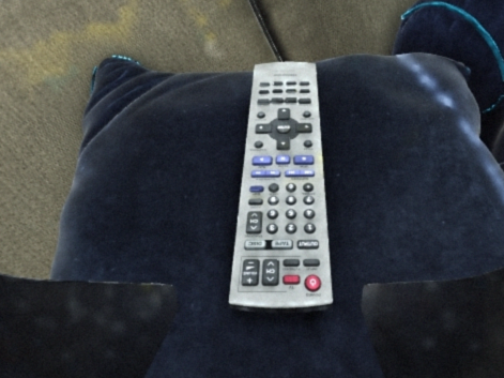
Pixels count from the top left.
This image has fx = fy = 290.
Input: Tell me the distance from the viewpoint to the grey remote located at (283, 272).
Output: 5.6 in
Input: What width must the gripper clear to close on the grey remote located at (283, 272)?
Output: 1.9 in
